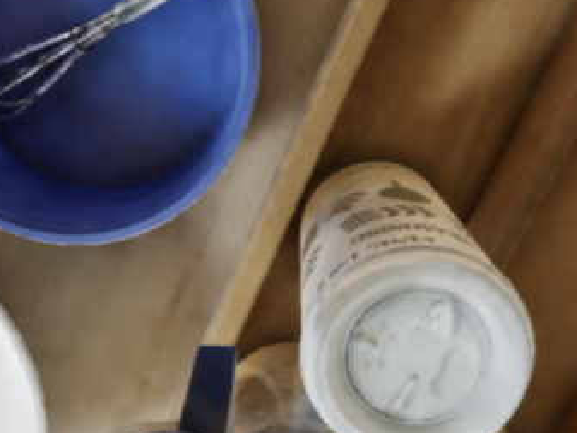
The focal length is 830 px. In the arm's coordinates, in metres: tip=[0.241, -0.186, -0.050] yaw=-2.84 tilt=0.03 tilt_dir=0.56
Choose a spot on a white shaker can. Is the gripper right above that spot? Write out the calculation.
White shaker can: at (410, 281)
Going straight down, the gripper lands at: (398, 359)
Error right in the image ≈ 0.001 m
Error up in the image ≈ 0.017 m
Image right, in the arm's axes = (cos(yaw), sin(yaw)) = (cos(-2.84), sin(-2.84)) = (-0.955, -0.297)
Image up, in the arm's axes = (-sin(yaw), cos(yaw)) = (0.297, -0.955)
Move = error right * image right + error up * image up = 0.001 * (-0.955, -0.297) + 0.017 * (0.297, -0.955) = (0.004, -0.017) m
New position = tip + move = (0.241, -0.186) + (0.004, -0.017) = (0.245, -0.203) m
Distance to move = sqrt(0.004^2 + (-0.017)^2) = 0.017 m
Lined up (within 0.02 m)? 0.017 < 0.02, so yes
